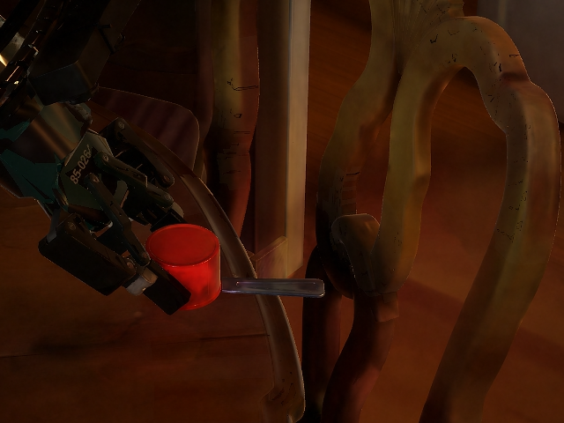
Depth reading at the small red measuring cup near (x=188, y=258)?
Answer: Approximately 123 cm.
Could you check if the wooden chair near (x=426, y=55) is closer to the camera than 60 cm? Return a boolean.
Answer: False
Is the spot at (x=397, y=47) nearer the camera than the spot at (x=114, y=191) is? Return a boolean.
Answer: False
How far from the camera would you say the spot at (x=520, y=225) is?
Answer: About 124 cm.
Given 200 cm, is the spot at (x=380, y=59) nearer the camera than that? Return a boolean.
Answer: True
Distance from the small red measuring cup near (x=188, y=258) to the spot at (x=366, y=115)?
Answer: They're about 29 cm apart.
